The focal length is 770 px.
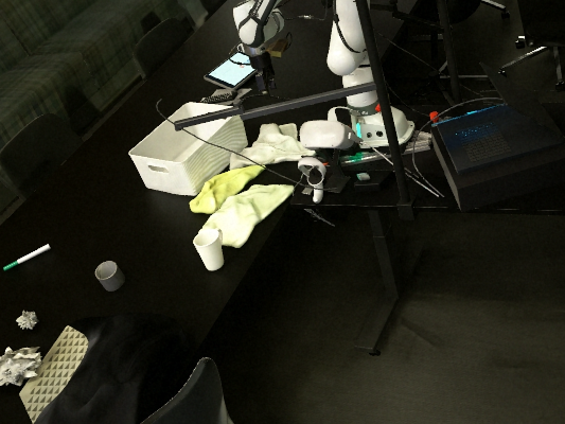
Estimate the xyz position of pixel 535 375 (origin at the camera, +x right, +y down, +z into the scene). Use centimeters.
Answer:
(89.2, 57.7, 269.9)

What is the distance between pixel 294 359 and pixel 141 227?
806mm

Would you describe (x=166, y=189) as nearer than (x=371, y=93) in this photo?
No

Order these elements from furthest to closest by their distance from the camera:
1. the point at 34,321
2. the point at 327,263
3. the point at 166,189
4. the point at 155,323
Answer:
the point at 327,263 → the point at 166,189 → the point at 34,321 → the point at 155,323

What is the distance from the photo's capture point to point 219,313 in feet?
7.668

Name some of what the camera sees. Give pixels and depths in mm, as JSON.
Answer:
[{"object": "vr headset", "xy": [320, 128], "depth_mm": 2483}, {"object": "yellow cloth", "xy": [229, 182], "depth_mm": 2854}, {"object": "pale crumpled cloth", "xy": [235, 234], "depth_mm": 2598}, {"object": "open laptop", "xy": [526, 131], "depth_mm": 2377}, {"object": "patterned panel", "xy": [57, 366], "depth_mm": 2301}]

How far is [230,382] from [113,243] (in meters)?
0.737

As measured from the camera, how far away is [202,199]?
2.779m

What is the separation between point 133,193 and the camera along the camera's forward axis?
3045 mm

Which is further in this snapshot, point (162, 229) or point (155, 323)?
point (162, 229)

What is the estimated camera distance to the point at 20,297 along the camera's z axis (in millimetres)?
2690

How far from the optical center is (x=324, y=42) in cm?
368.1

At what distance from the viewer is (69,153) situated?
12.665 feet

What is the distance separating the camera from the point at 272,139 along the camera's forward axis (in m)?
3.035

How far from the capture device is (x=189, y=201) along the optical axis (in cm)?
288.4

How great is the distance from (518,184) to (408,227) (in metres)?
1.264

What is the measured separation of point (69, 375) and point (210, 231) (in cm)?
61.6

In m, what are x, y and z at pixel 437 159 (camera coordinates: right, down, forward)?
(0.513, -0.174, 2.549)
